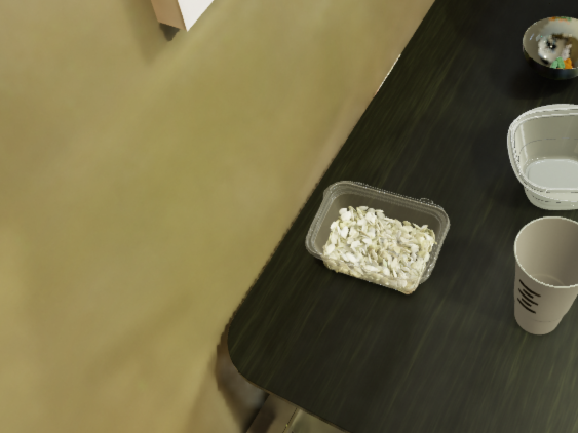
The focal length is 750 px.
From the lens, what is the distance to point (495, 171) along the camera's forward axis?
1174mm

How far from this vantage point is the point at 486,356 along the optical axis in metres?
1.010

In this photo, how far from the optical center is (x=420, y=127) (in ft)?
4.074

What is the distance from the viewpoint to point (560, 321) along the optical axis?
1.024m

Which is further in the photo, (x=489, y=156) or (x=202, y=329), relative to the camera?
(x=489, y=156)

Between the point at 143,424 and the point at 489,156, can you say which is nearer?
the point at 143,424

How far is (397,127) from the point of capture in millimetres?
1248

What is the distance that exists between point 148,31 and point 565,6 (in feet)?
3.103

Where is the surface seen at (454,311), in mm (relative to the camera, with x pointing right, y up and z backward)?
(232, -133, -1052)

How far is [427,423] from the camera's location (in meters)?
0.970

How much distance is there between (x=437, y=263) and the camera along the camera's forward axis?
1.097 m

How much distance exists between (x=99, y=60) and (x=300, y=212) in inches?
23.05

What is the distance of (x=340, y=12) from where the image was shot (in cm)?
104.7

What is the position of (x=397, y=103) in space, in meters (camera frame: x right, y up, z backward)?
(0.186, 0.195, -1.278)

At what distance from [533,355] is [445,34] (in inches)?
24.67

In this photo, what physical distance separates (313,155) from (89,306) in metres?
0.500
